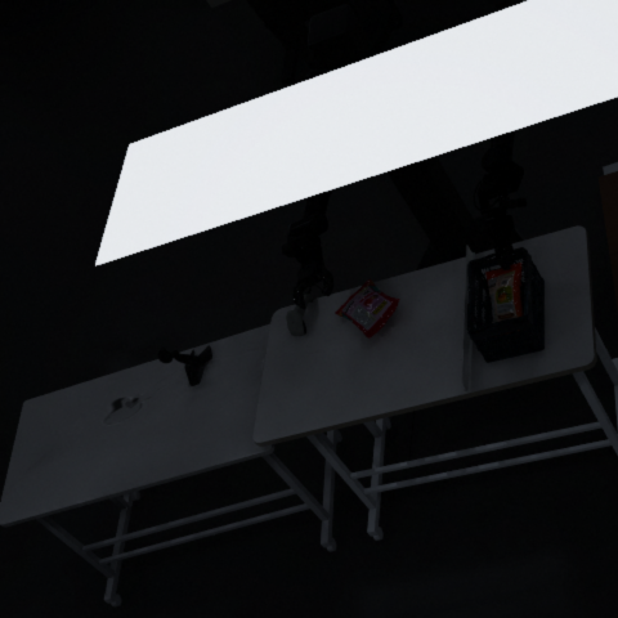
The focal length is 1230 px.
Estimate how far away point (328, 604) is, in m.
4.540
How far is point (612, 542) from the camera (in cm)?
419.0
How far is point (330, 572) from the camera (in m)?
4.632
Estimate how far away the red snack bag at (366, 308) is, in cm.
453.0
